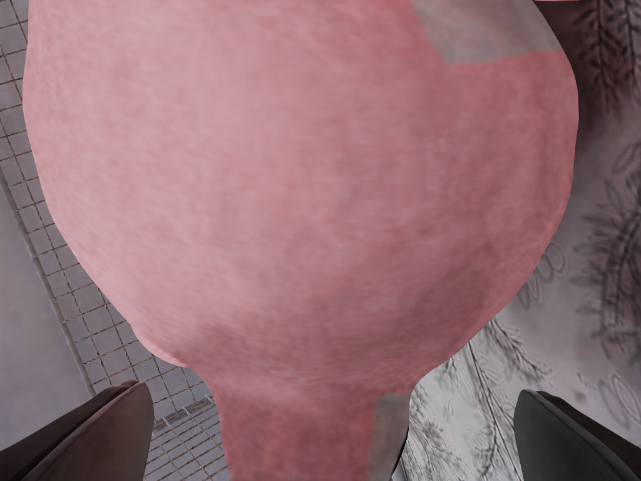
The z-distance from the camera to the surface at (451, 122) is 0.099 meters.
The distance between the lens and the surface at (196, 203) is 0.109 meters.
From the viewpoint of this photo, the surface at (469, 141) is 0.100 meters away.
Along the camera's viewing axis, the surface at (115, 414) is 0.126 meters out.
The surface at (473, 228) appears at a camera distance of 0.106 meters.
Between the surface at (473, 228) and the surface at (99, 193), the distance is 0.058 meters.
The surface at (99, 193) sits 0.121 meters from the camera.
